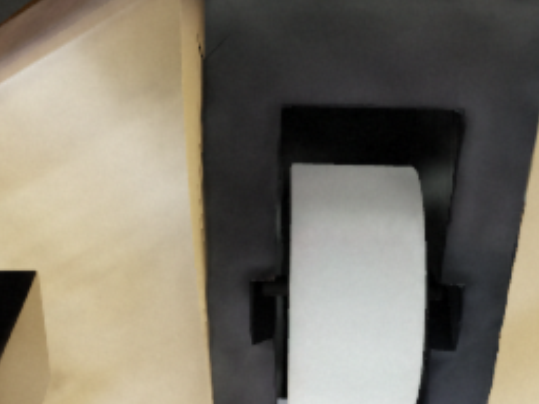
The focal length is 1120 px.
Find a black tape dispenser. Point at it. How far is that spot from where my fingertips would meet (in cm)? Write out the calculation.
Where the fingertips would meet: at (298, 289), depth: about 18.7 cm
Black tape dispenser: at (337, 197), depth: about 16.8 cm
Ahead = object depth - fingertip depth = 16.8 - 18.7 = -1.9 cm
Right of the fingertips: about 0.6 cm
Down from the fingertips: about -1.6 cm
Distance = sqrt(ahead^2 + right^2 + down^2) = sqrt((-1.9)^2 + 0.6^2 + (-1.6)^2) = 2.6 cm
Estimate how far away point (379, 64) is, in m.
0.15
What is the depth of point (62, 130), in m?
0.21
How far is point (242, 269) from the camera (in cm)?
16.8
